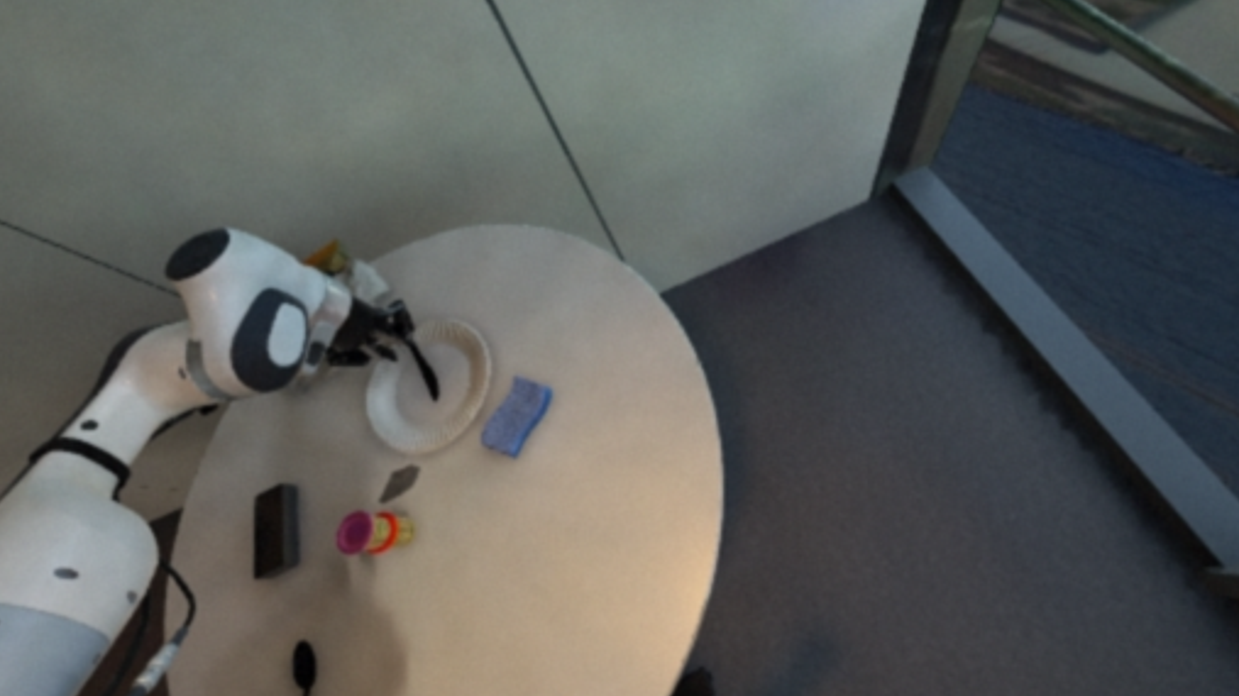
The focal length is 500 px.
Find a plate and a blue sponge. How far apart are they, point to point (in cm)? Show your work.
Plate: pixel (438, 340), depth ≈ 87.8 cm
Blue sponge: pixel (519, 426), depth ≈ 75.5 cm
Gap across the image ≈ 20.6 cm
Depth gap = 87.8 - 75.5 = 12.3 cm
Distance = √(gap across the image² + depth gap²) = √(20.6² + 12.3²) = 24.0 cm
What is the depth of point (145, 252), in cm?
107.0
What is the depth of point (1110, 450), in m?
1.468
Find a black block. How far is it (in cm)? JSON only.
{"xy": [282, 528], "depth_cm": 75.5}
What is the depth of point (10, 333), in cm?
111.5
